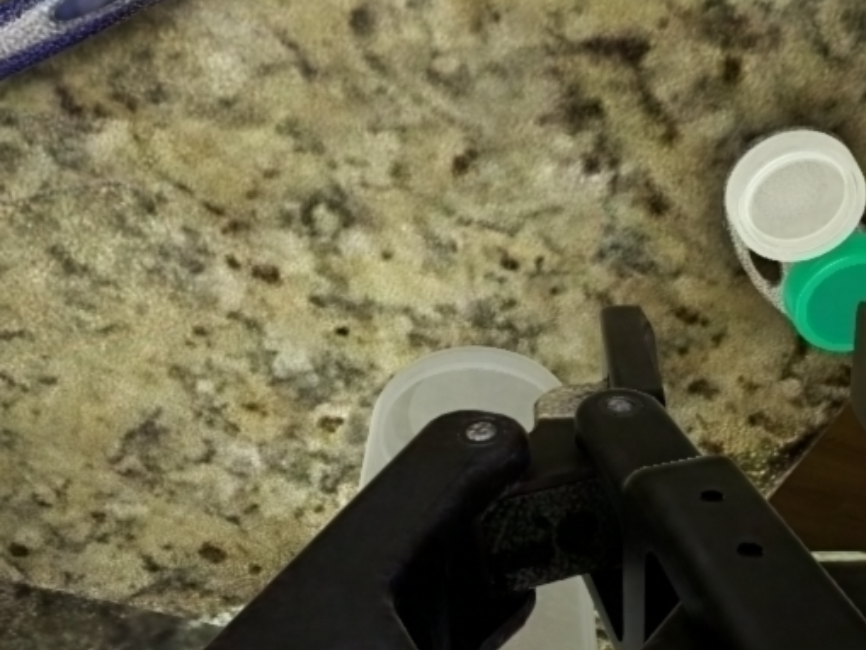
Q: Which direction along the image's vertical axis must the gripper shift to point at pixel (33, 38)? Answer in JSON.
A: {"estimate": "up"}
Q: How far does the hand need to go straight ahead to be even with pixel (785, 97)? Report lengths in millimetres. Answer in JSON.
A: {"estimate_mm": 58}
Q: Quick one: lateral offset from the jaws to pixel (417, 249)? Report lengths in millimetres. Answer in JSON. Count left as positive.
A: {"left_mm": 69}
Q: What is the depth gap between the gripper fingertips and pixel (33, 38), along the approach direction only? Report lengths in millimetres. Answer in JSON.
A: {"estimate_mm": 25}
Q: How far does the TCP still need to travel forward to reach the level of pixel (417, 249)? Report lengths in millimetres. Answer in JSON.
A: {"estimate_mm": 64}
